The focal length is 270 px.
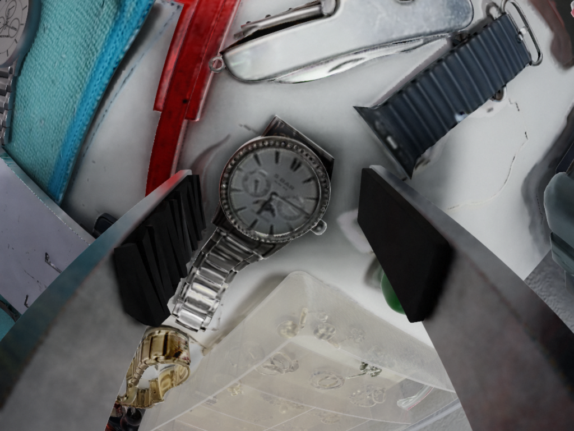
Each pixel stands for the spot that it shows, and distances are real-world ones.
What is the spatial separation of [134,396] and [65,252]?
95mm

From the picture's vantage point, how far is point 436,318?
0.043m

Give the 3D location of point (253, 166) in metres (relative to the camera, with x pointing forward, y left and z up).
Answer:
(0.083, 0.011, 0.015)

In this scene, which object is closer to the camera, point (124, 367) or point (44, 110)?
point (124, 367)

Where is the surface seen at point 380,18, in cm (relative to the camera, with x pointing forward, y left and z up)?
(6.3, -2.8, 5.9)

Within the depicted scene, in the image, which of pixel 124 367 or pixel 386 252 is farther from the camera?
pixel 386 252

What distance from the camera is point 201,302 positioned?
0.378 feet

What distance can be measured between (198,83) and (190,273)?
7.6cm

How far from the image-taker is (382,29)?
0.065 meters

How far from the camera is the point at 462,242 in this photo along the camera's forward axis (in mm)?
39

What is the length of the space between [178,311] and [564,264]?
19.5cm

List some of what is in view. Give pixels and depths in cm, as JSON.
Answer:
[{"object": "dark blue watch strap", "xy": [451, 85], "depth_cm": 7.5}, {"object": "silver pocket knife", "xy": [269, 51], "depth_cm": 6.8}, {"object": "silver watch", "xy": [260, 198], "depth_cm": 8.7}, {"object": "gold watch", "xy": [149, 347], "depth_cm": 11.6}]

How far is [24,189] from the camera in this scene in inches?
3.18

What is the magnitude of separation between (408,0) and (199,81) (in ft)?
0.239

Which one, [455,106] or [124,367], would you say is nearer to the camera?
[124,367]

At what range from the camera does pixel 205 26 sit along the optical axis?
0.070m

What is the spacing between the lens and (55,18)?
5.7 centimetres

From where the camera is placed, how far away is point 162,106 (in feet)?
0.262
